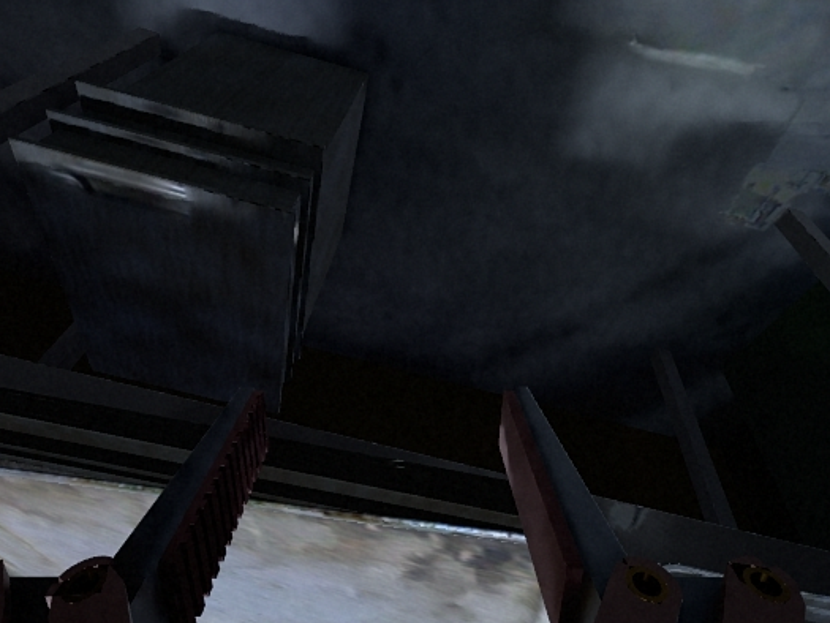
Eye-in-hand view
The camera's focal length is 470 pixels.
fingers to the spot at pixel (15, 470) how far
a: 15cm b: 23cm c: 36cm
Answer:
a
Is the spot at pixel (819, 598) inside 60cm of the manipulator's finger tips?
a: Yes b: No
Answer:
a
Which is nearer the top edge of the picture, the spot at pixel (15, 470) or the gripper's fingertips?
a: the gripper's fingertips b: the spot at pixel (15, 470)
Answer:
a
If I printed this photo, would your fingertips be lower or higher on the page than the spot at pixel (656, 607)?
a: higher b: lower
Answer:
a
